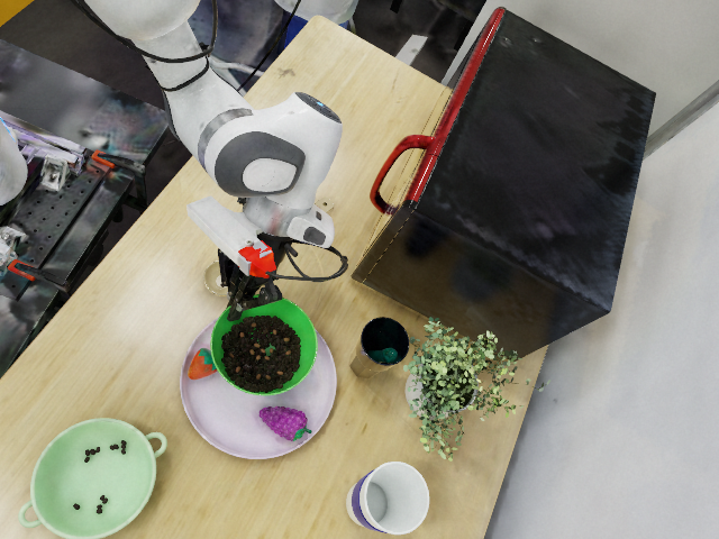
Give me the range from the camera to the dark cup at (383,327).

Around 903 mm.

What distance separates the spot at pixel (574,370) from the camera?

Around 1025 mm.

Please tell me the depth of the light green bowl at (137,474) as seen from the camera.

Around 816 mm.

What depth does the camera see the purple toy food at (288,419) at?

Around 859 mm.

